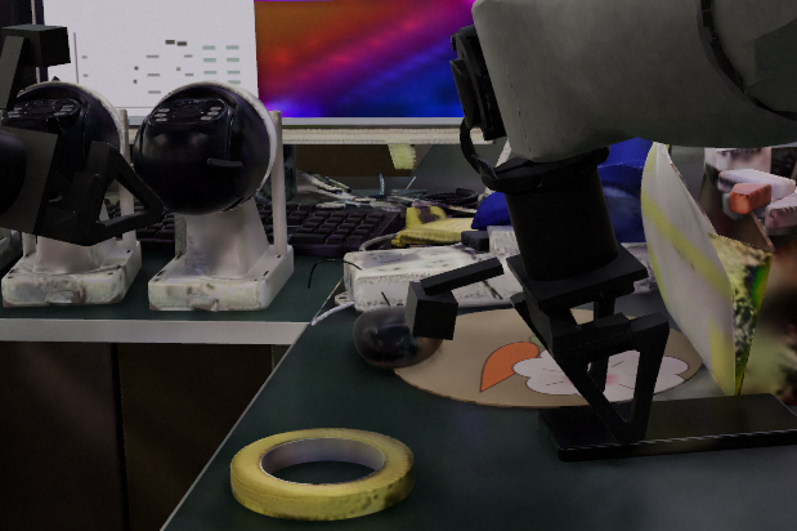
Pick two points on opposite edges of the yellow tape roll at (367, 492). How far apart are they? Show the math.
Real size ~ 10.3 cm
Opposite edges: (230, 474), (414, 474)
Apparent size = 414 - 230 = 184 px
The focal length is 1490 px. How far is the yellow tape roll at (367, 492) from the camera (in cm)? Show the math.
Distance from the camera = focal length * real size / apparent size = 1490 * 10.3 / 184 = 83.4 cm
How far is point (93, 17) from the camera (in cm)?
155.5
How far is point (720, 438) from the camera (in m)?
0.889
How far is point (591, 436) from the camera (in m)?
0.893
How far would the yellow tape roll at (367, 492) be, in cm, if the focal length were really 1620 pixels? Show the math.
Distance from the camera = focal length * real size / apparent size = 1620 * 10.3 / 184 = 90.7 cm
